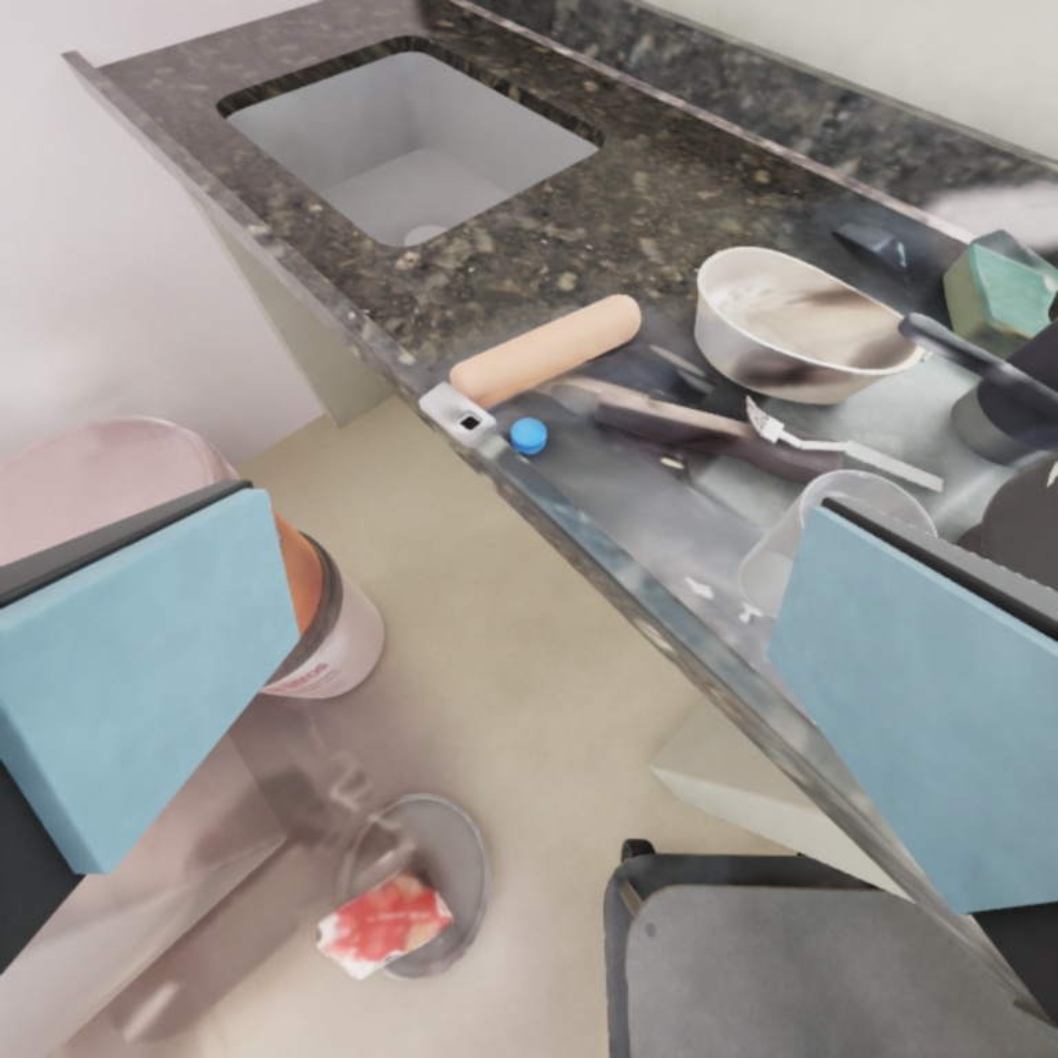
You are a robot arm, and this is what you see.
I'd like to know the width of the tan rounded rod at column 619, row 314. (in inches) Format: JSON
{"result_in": 1.6}
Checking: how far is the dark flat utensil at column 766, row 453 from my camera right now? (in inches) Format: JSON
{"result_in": 13.3}
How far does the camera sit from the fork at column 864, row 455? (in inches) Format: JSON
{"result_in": 13.3}
